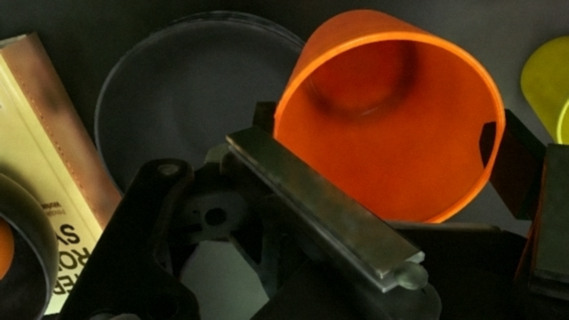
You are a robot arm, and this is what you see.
Along the viewing direction, how far away is pixel 420,319?
I'd say 7.3 cm.
Looking at this photo, what's the depth of pixel 343,261?
8.3 cm.
Using depth, how far is pixel 191,287 from pixel 92,128?
I get 19.5 cm.
Relative to the camera, is pixel 92,128 nearer than pixel 254,229? Write 1 for yes and 0 for no.
0
I'm checking: pixel 530,139 further than 8 cm from the camera? Write 1 for yes and 0 for no.
1
Seen from the camera, which is farther off, pixel 191,287 or pixel 325,176?
pixel 191,287
